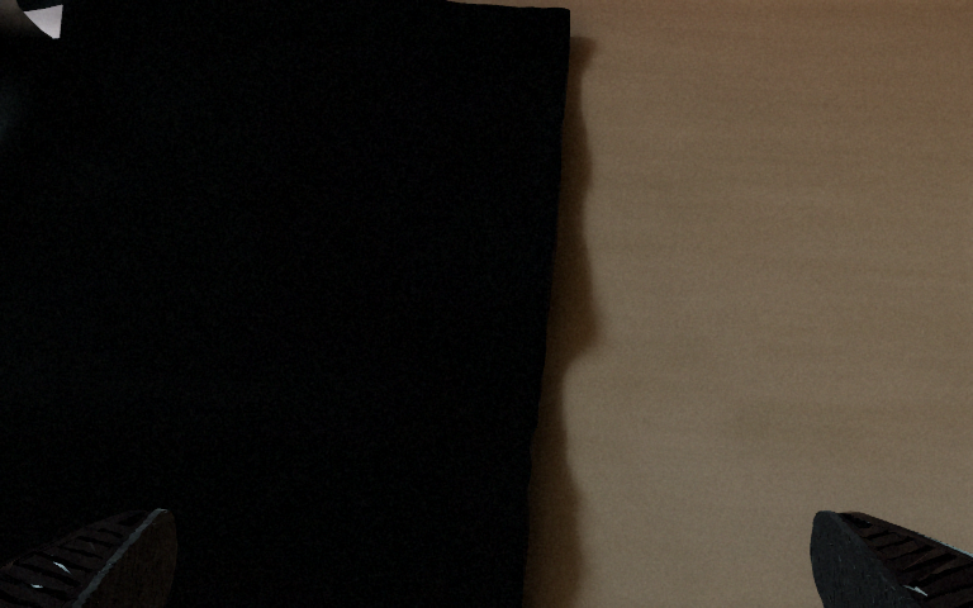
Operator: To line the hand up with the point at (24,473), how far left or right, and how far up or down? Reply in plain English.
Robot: Needs 10.4 cm left and 3.5 cm down to point at the point at (24,473).
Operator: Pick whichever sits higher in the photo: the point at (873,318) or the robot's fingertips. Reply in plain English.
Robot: The point at (873,318) is higher in the photo.
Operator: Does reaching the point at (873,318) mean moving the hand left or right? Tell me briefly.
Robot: Right, judging by the image.
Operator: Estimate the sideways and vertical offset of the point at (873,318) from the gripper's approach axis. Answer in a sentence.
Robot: In the gripper's own frame, pointing the fingers straight at the point at (873,318) calls for a shift of 10.0 cm right and 1.9 cm down.
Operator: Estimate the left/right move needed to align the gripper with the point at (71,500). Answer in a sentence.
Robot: It comes to 9.3 cm left.
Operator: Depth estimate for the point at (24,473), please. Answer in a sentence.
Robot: The point at (24,473) sits about 23.6 cm away.
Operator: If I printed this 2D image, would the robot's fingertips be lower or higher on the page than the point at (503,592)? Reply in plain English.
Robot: The robot's fingertips are higher in the 2D image.
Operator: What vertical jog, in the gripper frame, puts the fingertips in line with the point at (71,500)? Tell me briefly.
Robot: Estimate: 3.9 cm down.
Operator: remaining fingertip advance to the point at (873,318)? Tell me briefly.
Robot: 10.3 cm forward.
